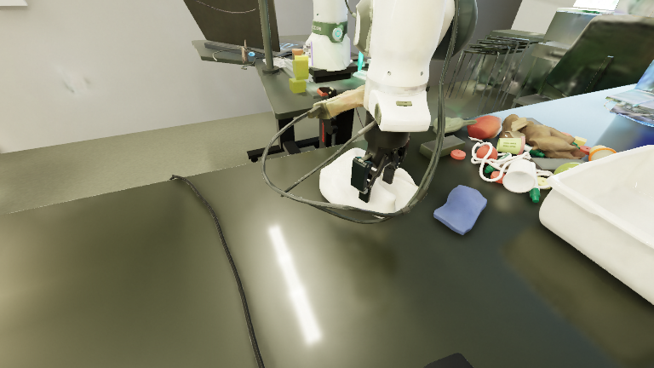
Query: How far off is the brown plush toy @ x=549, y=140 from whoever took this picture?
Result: 26.9 inches.
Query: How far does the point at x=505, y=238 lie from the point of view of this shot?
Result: 19.3 inches.
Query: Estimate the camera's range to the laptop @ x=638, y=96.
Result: 41.4 inches.
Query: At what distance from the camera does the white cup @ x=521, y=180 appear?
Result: 24.0 inches.
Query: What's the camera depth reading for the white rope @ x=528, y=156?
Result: 26.1 inches.
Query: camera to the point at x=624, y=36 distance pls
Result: 55.4 inches.
